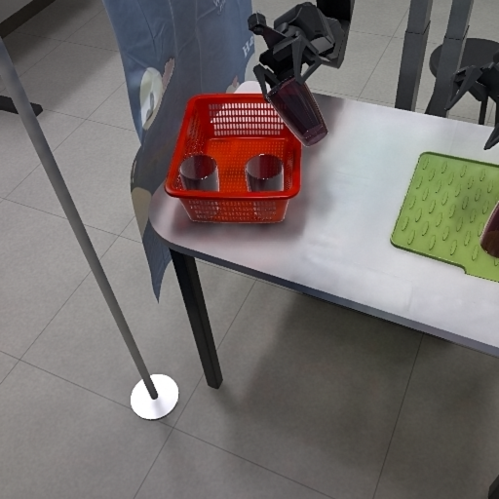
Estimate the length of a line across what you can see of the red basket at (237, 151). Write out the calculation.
Actual size ≈ 26.7 cm
Edge pixels: (172, 156), (300, 159)
Size in pixels = √((300 − 172)² + (159 − 156)²) = 128 px
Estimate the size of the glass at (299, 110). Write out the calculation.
Actual size ≈ 13.8 cm
Edge pixels: (280, 82), (319, 140)
Size in pixels = √((319 − 280)² + (140 − 82)²) = 70 px
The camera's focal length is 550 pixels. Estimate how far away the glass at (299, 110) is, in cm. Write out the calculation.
Depth = focal length × actual size / size in pixels = 550 × 13.8 / 70 = 108.4 cm
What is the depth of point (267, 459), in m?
1.574
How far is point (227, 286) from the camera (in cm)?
198.9
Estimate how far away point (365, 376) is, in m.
1.718
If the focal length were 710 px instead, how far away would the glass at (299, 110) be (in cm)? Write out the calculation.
Depth = focal length × actual size / size in pixels = 710 × 13.8 / 70 = 140.0 cm
